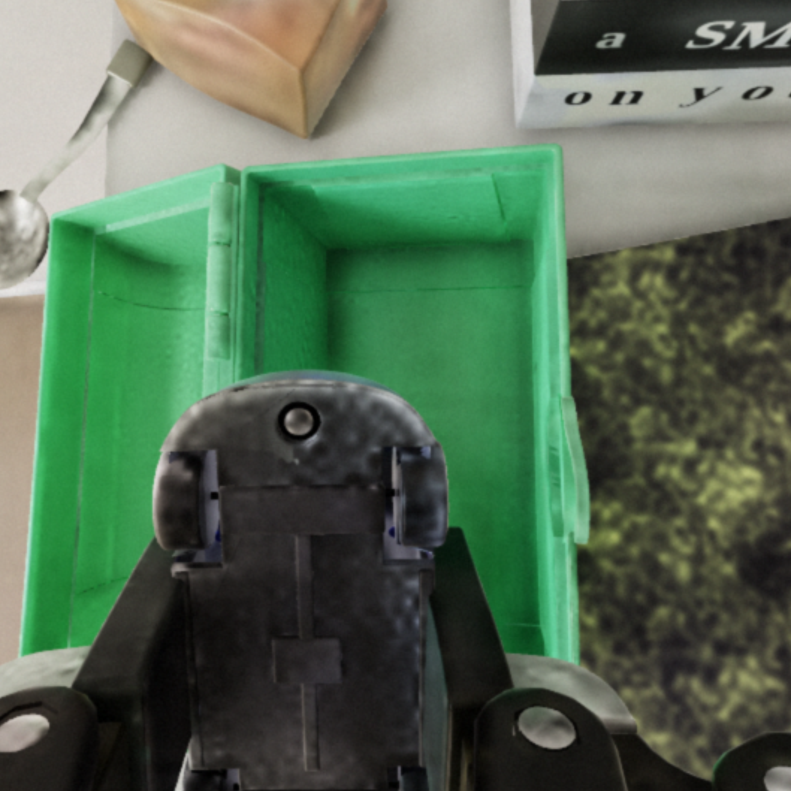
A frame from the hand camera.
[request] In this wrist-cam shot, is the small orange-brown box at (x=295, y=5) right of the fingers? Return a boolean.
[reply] false
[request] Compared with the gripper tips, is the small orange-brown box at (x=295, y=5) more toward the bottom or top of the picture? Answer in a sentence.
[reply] The small orange-brown box at (x=295, y=5) is closer to the top edge than the gripper tips.
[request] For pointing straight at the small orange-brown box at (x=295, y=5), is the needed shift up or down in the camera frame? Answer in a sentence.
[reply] For the jaws to point directly at the small orange-brown box at (x=295, y=5), the camera frame direction is up.
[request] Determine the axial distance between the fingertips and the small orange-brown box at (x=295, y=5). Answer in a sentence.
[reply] The approach-axis offset between the TCP and the small orange-brown box at (x=295, y=5) is 129 millimetres.
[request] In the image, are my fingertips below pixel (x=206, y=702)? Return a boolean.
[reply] False.
